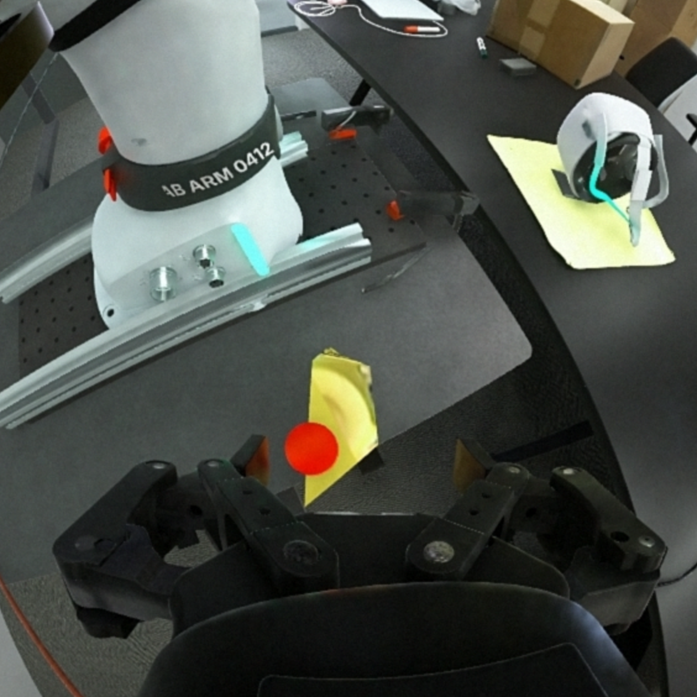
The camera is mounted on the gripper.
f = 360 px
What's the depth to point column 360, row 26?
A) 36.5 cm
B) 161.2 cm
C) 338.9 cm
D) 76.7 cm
D
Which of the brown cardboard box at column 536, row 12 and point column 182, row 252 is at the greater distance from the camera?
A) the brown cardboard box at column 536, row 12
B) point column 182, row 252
A
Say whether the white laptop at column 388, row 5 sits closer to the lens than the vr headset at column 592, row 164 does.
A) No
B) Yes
A
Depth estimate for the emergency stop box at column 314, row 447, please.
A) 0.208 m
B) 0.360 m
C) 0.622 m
A
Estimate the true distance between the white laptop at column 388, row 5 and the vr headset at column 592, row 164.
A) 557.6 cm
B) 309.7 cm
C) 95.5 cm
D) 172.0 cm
C
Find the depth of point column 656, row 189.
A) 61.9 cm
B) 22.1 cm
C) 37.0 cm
A
